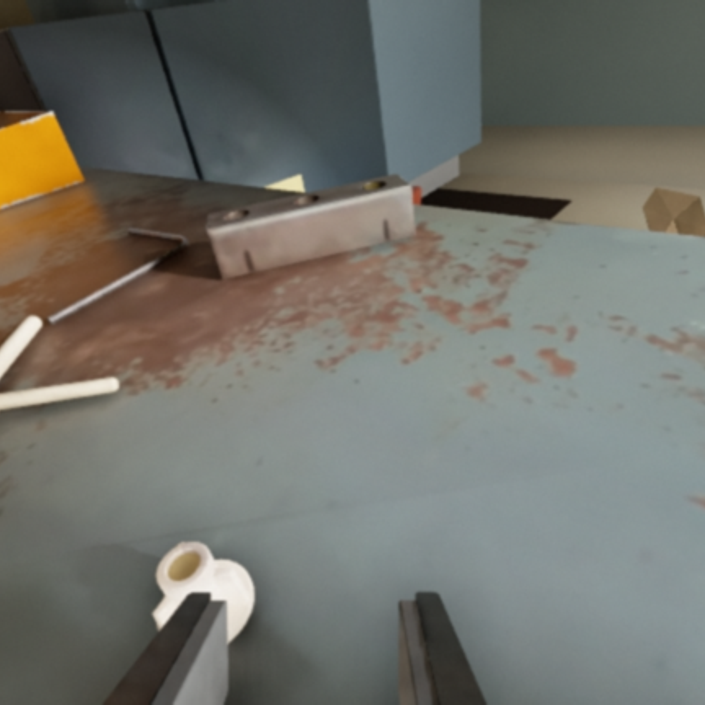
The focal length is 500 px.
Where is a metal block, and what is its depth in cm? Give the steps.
Location: (266, 232)
Opposite edges: (210, 247), (412, 202)
Size in the image = sqrt((412 - 210)^2 + (247 - 202)^2) = 207 px
Physical size ≈ 11.8 cm
Depth = focal length * physical size / size in the image = 500 * 11.8 / 207 = 28.5 cm
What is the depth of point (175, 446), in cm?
17.9
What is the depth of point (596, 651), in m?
0.11
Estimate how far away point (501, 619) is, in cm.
11.4
